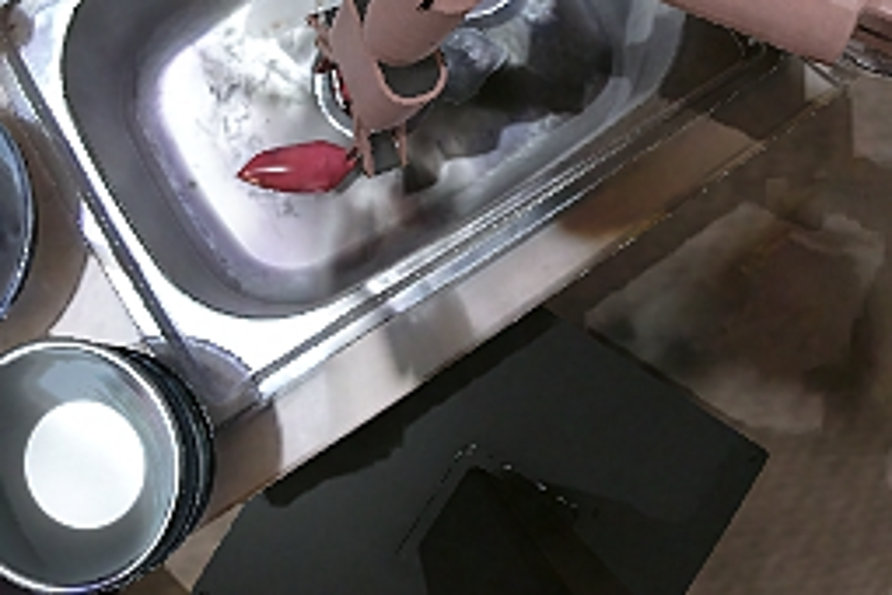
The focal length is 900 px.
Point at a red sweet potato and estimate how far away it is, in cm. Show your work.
Position in the image: (274, 166)
Edges: (241, 168), (352, 168)
Size in pixels = 352 - 241 = 111 px
Actual size: about 9.4 cm
Depth = focal length * actual size / size in pixels = 900 * 9.4 / 111 = 76.2 cm
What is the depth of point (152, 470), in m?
0.496
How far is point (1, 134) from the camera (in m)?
0.523
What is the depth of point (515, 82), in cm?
80.2
